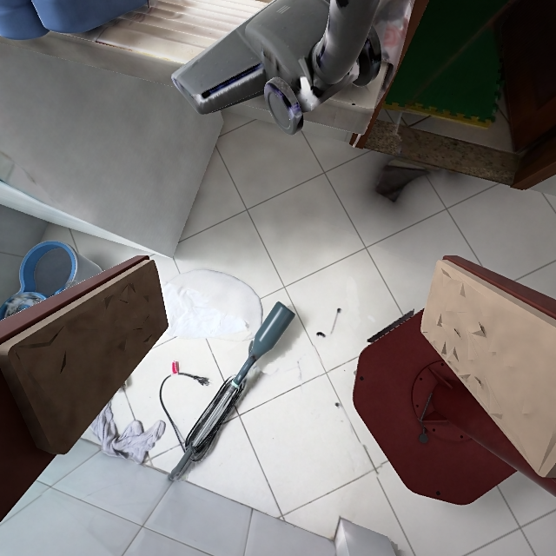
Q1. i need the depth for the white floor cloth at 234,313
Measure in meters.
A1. 1.094

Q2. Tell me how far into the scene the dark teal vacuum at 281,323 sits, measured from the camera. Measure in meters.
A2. 0.993

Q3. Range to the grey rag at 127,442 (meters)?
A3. 1.056

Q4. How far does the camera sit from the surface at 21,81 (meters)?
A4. 0.452

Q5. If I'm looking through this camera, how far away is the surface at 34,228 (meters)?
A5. 1.179

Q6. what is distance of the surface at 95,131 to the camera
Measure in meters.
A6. 0.615

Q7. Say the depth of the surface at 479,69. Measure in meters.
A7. 1.211

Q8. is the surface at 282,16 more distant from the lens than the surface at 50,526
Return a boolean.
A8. False

